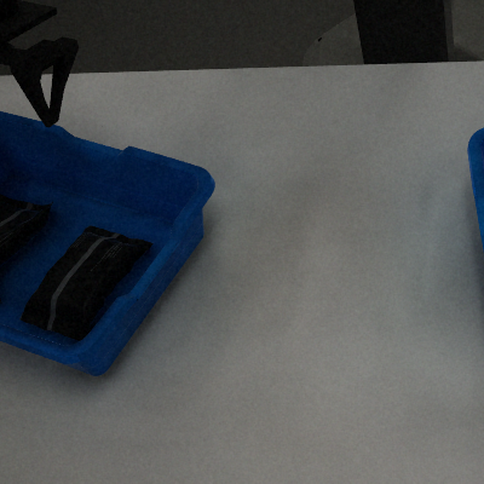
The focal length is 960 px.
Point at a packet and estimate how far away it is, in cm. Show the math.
Pixel: (69, 292)
Endpoints: (48, 330), (117, 233)
Size in pixels = sqrt((117 - 48)^2 + (330 - 233)^2) = 119 px
Actual size: about 12.4 cm
Depth = focal length * actual size / size in pixels = 960 * 12.4 / 119 = 100.0 cm
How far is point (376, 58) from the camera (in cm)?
136.9
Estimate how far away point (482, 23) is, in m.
1.65
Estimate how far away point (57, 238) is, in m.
1.02
